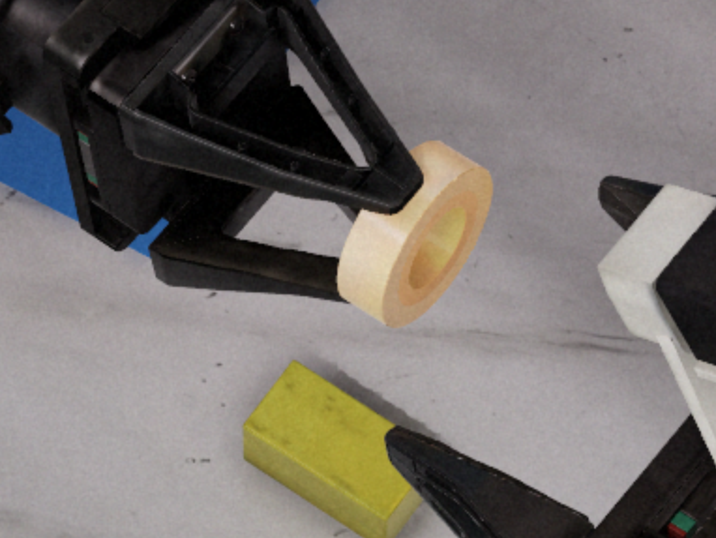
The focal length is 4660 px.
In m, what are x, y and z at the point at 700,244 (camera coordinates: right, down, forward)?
(0.085, -0.006, 1.165)

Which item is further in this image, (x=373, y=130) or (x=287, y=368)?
(x=287, y=368)

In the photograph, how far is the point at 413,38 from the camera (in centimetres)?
161.7

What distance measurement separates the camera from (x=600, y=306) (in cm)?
157.5

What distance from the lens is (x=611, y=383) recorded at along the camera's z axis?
156.3 cm

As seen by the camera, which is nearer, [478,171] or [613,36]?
[478,171]

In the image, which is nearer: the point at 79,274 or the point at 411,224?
the point at 411,224

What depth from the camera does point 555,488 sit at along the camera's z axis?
5.077 feet

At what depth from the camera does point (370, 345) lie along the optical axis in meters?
1.568

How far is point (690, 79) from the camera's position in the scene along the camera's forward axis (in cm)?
161.2

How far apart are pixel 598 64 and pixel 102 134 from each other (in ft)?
1.202

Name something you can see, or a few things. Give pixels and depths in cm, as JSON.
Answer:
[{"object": "yellow box", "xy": [342, 435], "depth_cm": 152.2}, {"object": "orange tape roll", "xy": [420, 254], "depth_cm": 130.4}]

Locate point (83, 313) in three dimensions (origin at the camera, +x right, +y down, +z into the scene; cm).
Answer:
(-9.3, 1.5, 157.1)

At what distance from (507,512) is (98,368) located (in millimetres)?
363

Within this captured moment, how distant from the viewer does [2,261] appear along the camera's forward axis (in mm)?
1579

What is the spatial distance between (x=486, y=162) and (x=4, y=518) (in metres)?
0.208

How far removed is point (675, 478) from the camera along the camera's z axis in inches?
47.86

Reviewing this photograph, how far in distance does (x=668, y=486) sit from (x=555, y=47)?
42.3 cm
